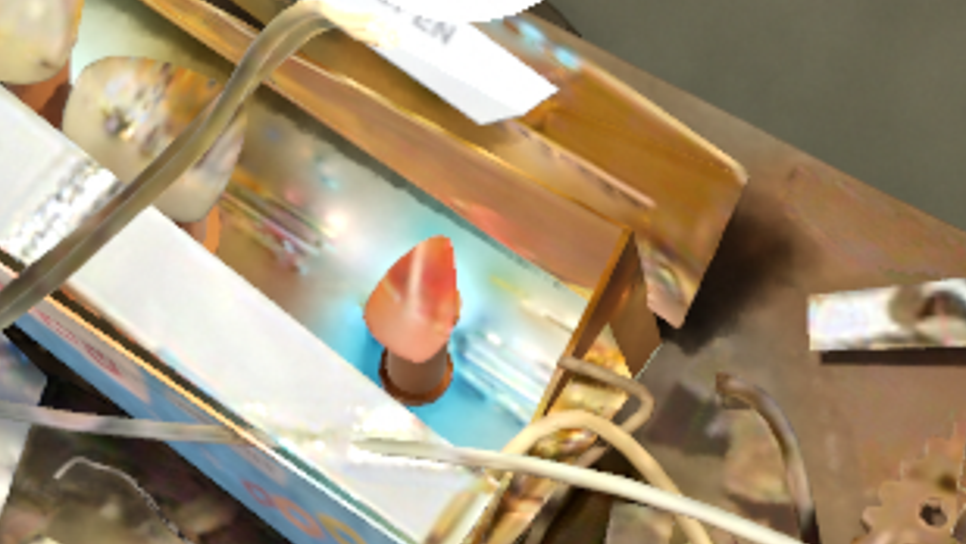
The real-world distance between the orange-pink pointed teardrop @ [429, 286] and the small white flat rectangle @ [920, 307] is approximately 0.14 m.
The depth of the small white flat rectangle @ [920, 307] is 1.70 m.
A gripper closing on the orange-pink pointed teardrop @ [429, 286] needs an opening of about 0.02 m.
